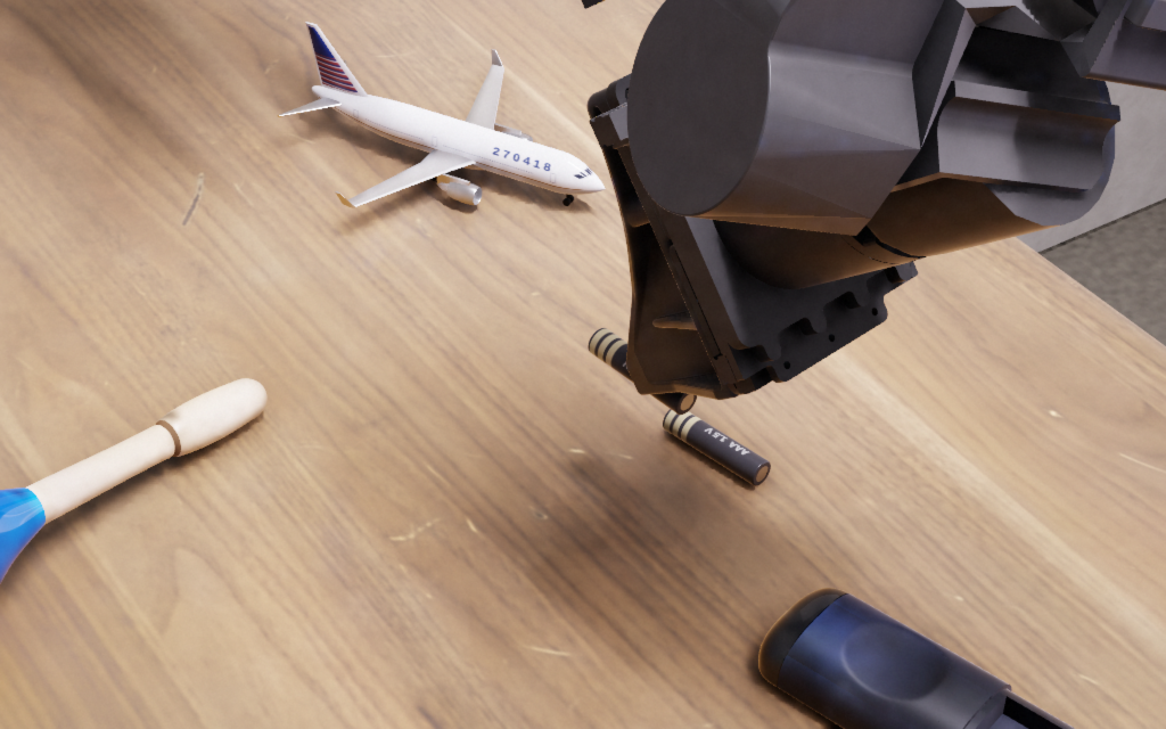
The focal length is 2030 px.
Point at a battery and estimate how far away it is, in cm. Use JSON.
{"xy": [682, 426], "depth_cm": 73.7}
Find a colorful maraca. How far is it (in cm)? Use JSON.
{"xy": [132, 457], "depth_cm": 70.7}
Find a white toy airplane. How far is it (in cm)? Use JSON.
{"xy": [413, 129], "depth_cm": 86.6}
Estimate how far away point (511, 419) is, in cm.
75.3
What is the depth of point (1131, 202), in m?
2.315
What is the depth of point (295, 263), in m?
0.826
